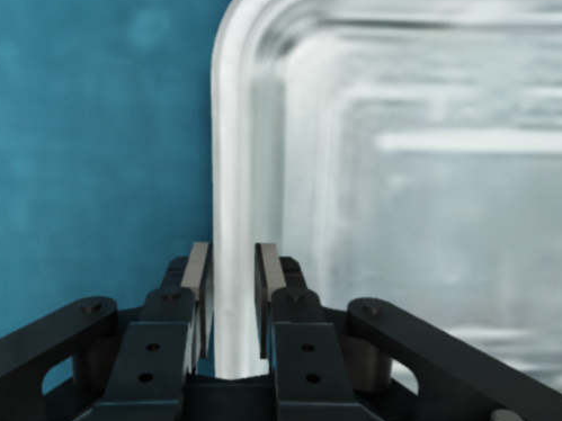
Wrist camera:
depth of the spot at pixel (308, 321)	10.6 cm
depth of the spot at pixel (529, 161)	17.0 cm
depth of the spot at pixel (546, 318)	19.0 cm
